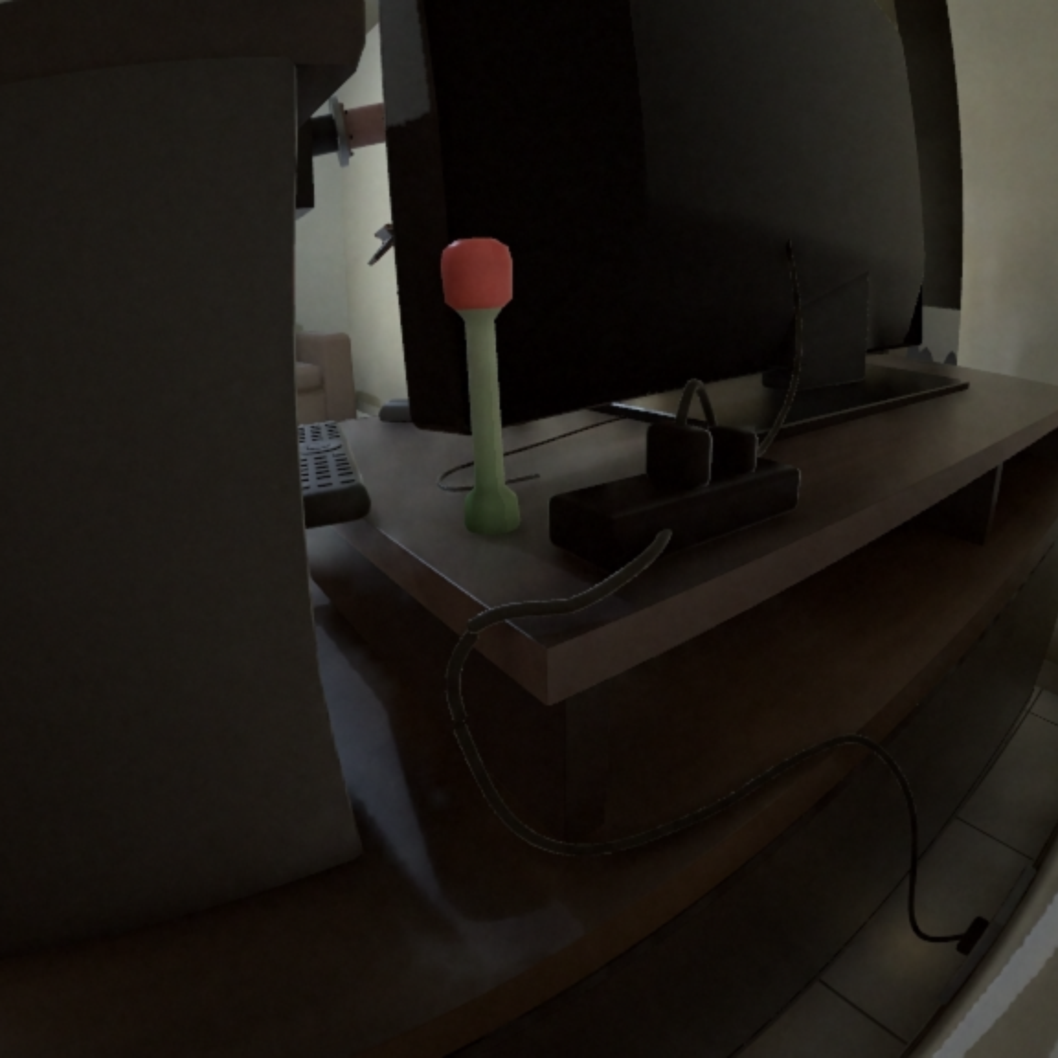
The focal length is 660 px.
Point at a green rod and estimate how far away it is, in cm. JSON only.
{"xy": [482, 515], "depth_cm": 30.5}
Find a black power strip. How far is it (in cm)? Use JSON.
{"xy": [687, 495], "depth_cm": 27.5}
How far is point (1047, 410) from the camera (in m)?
0.627
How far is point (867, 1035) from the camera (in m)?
0.566
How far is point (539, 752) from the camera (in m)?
0.279
